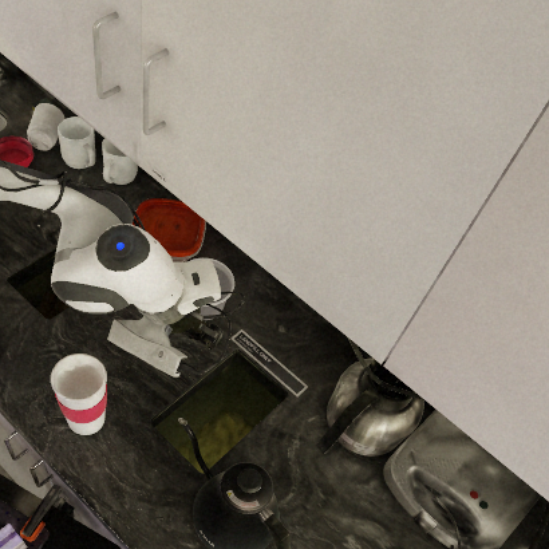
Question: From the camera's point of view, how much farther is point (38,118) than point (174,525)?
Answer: Depth-wise, point (38,118) exceeds point (174,525) by 459 millimeters.

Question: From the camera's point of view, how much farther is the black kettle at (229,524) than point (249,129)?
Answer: Depth-wise, the black kettle at (229,524) exceeds point (249,129) by 244 millimeters.

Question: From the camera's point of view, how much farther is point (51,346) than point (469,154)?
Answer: Depth-wise, point (51,346) exceeds point (469,154) by 668 millimeters.

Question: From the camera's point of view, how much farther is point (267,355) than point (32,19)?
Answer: Depth-wise, point (267,355) exceeds point (32,19) by 394 millimeters.

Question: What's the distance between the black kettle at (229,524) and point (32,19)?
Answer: Between the black kettle at (229,524) and point (32,19), the distance is 777 millimeters.

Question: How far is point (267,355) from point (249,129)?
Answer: A straight line from point (267,355) to point (249,129) would be 657 millimeters long.

